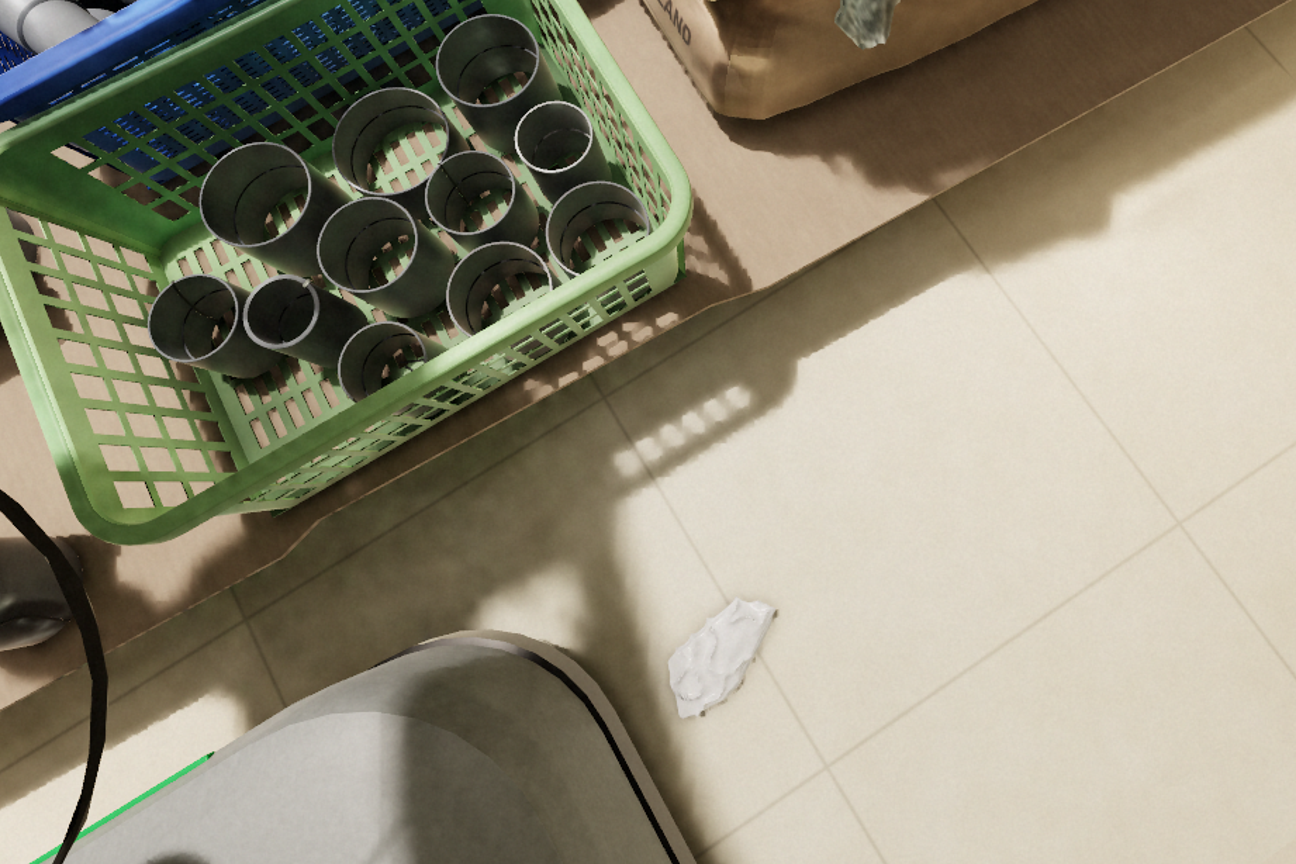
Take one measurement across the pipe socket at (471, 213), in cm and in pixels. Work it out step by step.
True size: about 7.1 cm
Edge pixels: (446, 232), (517, 180)
Size in the image = sqrt((517 - 446)^2 + (232 - 180)^2) = 88 px
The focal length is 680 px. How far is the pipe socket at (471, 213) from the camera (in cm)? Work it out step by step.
Distance from the camera = focal length * true size / size in the image = 680 * 7.1 / 88 = 54.9 cm
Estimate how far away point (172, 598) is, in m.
0.565
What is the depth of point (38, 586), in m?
0.533
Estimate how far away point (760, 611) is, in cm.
67.3
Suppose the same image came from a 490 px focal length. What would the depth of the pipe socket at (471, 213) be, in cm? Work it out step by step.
Distance from the camera = focal length * true size / size in the image = 490 * 7.1 / 88 = 39.5 cm
